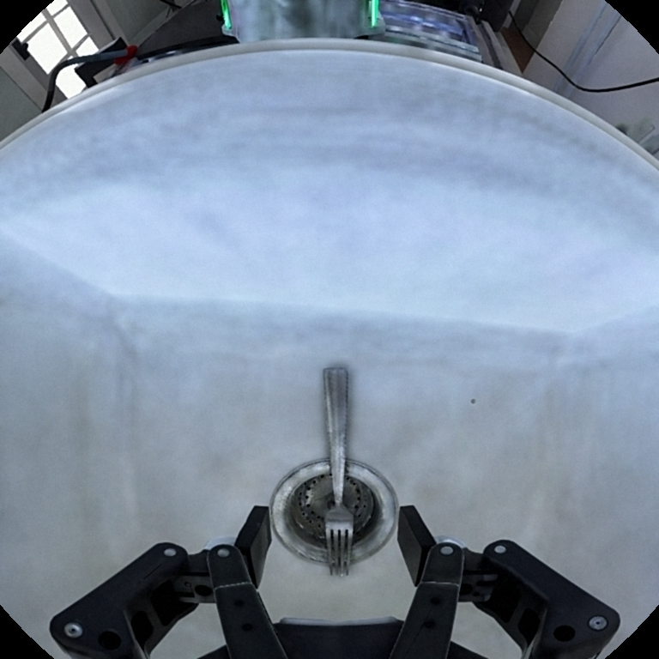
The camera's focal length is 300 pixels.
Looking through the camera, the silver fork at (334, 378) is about 241 mm away.
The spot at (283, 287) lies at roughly 177 mm from the camera.
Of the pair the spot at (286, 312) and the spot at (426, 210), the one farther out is the spot at (286, 312).
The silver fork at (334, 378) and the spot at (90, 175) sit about 215 mm from each other.
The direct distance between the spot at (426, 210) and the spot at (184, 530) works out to 327 mm.
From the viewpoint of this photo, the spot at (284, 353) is 246 mm away.
